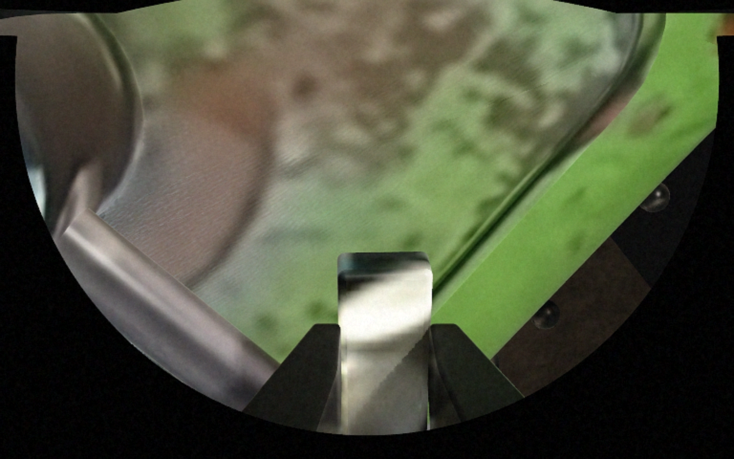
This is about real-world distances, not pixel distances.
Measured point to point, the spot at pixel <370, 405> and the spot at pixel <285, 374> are 0.025 metres apart.
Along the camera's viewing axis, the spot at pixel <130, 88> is 0.163 metres out.
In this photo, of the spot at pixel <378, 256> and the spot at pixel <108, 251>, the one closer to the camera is the spot at pixel <378, 256>.
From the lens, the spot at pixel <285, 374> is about 0.108 metres away.
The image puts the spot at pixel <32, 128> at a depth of 0.127 metres.
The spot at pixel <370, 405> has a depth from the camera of 0.128 metres.
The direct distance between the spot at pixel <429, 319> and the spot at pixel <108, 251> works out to 0.063 metres.
